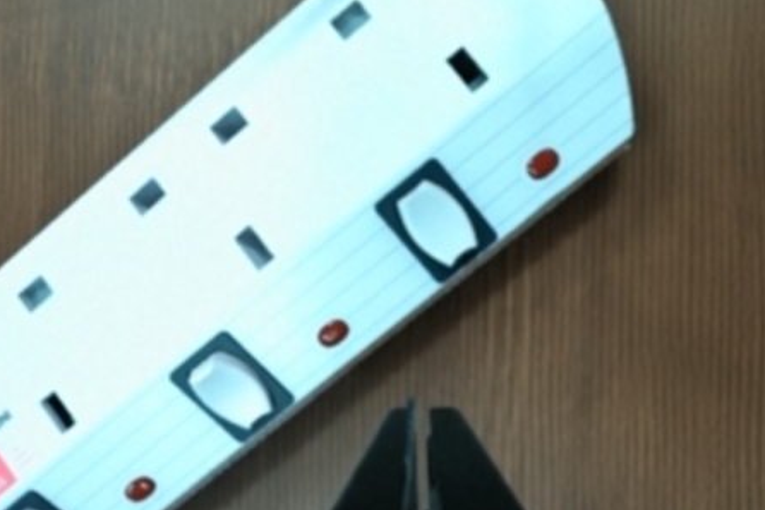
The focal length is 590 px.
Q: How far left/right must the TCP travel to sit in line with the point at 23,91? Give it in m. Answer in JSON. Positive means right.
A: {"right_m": -0.101}
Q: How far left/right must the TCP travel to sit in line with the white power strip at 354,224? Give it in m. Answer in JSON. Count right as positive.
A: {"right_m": -0.012}
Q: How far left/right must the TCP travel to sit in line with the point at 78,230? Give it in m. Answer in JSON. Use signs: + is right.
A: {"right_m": -0.070}
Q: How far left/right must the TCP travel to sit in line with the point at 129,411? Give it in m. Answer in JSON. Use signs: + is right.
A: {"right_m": -0.059}
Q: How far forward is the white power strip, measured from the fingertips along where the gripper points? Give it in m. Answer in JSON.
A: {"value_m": 0.035}
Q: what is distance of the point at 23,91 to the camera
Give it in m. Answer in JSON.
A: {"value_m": 0.152}
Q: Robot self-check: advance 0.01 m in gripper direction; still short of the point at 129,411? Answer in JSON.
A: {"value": true}
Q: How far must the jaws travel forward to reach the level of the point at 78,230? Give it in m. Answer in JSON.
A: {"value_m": 0.041}
